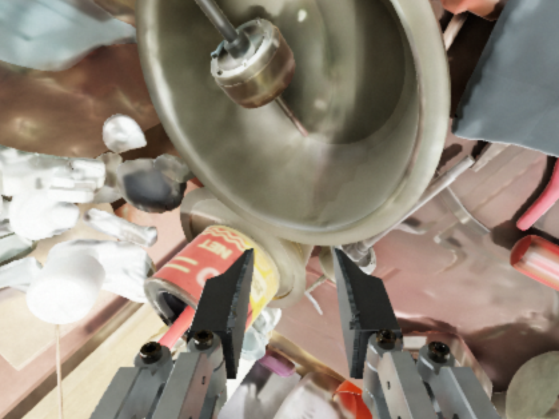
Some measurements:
Query: What's the range from the camera to pixel x=462, y=315 (cm)? No need to be exact. Use a full sentence.
Result: Relative to the camera, pixel x=462, y=315 sits at a depth of 29 cm.
Query: Q: distance between pixel x=102, y=336 and the motor rotor seen at x=252, y=72 (cm)? No need to be exact. Use a full sentence.
Result: Measured in 3D, the distance from pixel x=102, y=336 to the motor rotor seen at x=252, y=72 is 43 cm.
Query: Measure how far pixel x=111, y=162 and pixel x=447, y=198 are from each other. [cm] No need to be exact. Use a full sentence.
Result: Pixel x=111, y=162 and pixel x=447, y=198 are 32 cm apart.
Query: Quick one: depth of the motor rotor seen at x=252, y=72 (cm)? No need to be exact. Use a full sentence.
Result: The motor rotor seen at x=252, y=72 lies at roughly 19 cm from the camera.
